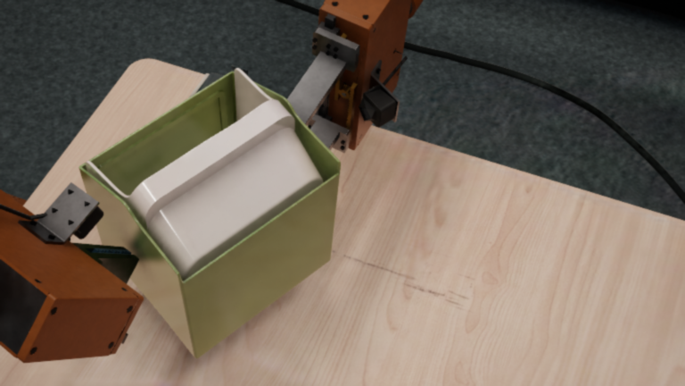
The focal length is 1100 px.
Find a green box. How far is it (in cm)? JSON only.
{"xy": [237, 247], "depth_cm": 76.2}
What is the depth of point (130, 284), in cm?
93.7
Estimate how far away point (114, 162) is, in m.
0.815
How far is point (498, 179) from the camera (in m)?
1.013
